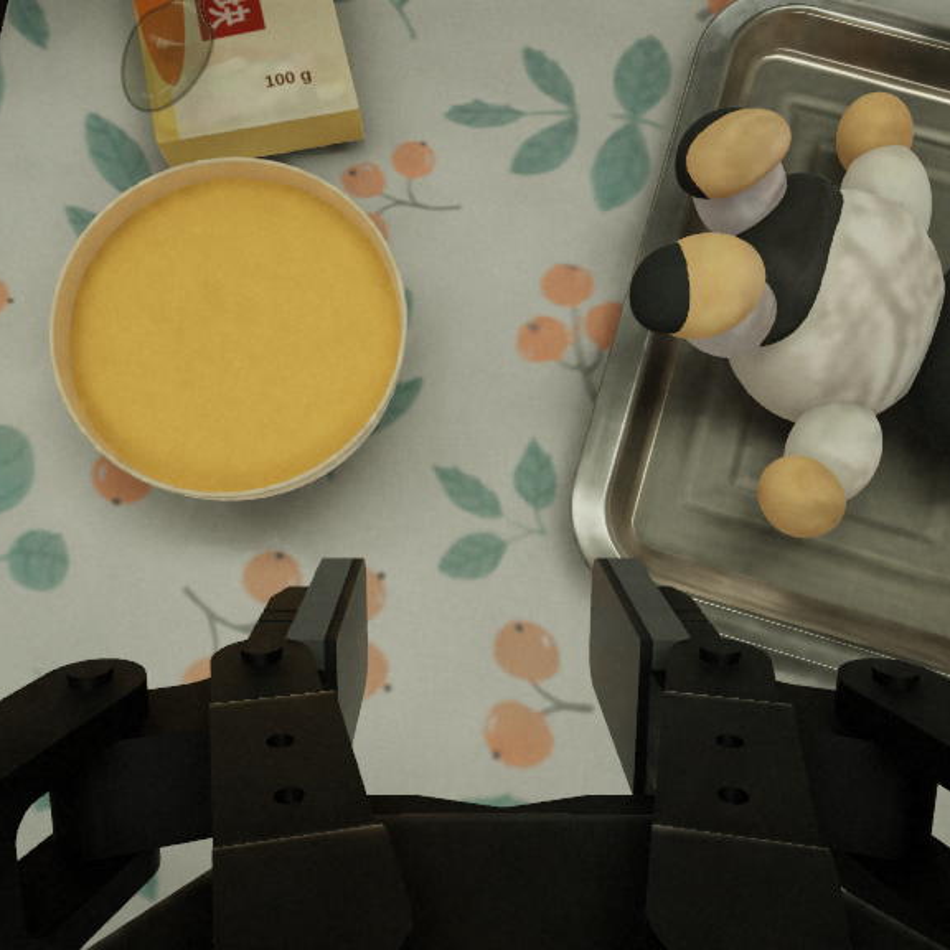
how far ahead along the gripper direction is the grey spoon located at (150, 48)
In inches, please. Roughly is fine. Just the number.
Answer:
9
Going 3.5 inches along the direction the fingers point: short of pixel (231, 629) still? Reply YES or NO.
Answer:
YES
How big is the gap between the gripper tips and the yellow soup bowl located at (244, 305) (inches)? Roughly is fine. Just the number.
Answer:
8
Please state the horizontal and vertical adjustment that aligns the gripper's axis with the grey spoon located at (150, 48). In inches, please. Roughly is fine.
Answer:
5 to the left / 5 up
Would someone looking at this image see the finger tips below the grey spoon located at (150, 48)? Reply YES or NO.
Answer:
YES
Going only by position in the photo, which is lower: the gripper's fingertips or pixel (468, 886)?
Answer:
pixel (468, 886)
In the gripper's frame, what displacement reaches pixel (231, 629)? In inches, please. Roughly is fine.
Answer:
3 to the left / 3 down / 7 forward
